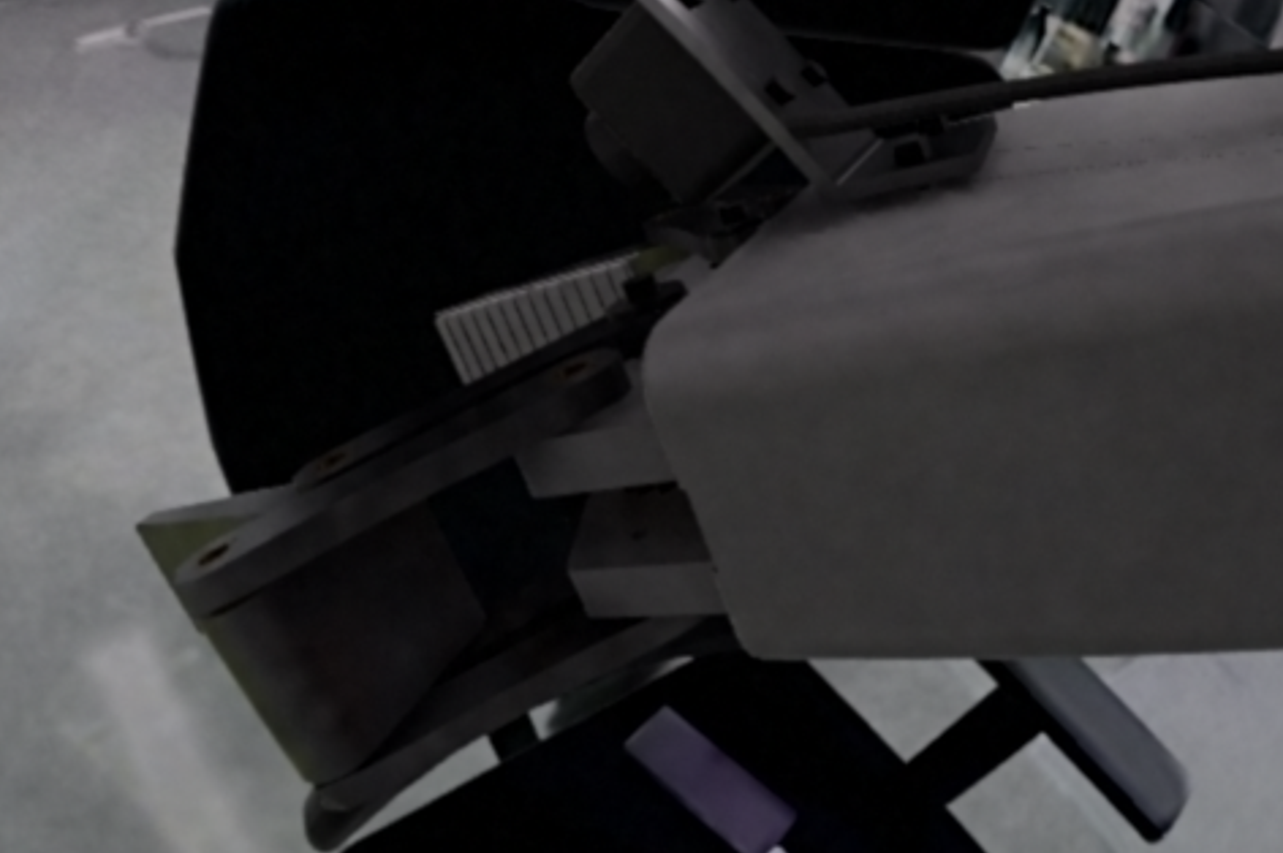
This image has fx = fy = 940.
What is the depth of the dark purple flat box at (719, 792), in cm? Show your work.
Physical size ~ 15.0 cm
Endpoints: (641, 728), (779, 841)
Size in the image = sqrt((779 - 641)**2 + (841 - 728)**2) = 178 px
Distance = focal length * physical size / size in the image = 940 * 15.0 / 178 = 79.2 cm
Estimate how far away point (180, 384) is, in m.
1.589
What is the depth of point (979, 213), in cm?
8.1
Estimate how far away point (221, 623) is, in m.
0.093
